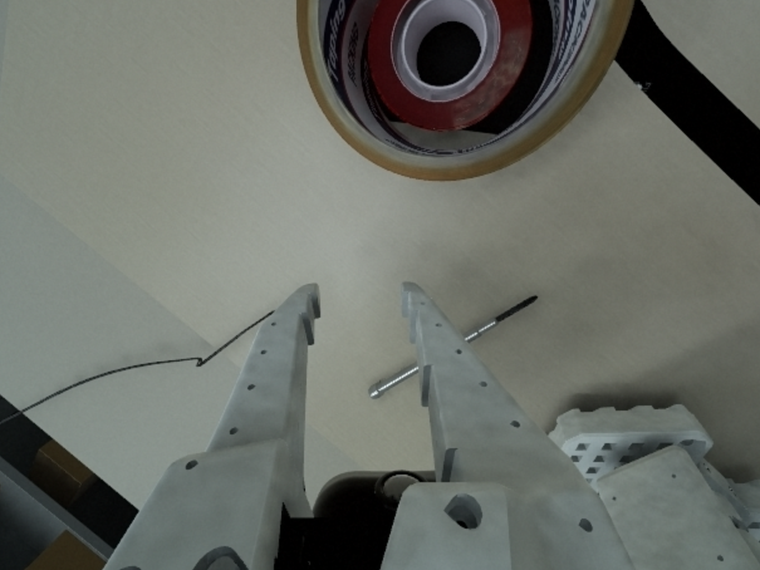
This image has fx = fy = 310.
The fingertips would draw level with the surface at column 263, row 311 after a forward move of 72 millimeters.
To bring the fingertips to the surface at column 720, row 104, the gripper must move 137 millimeters to the right, 54 millimeters up and 45 millimeters forward.
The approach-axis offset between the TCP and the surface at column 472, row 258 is 50 millimeters.
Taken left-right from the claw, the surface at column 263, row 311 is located 75 millimeters to the left.
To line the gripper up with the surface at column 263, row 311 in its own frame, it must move 82 millimeters down.
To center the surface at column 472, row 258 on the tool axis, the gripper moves 54 millimeters to the right and 22 millimeters down.
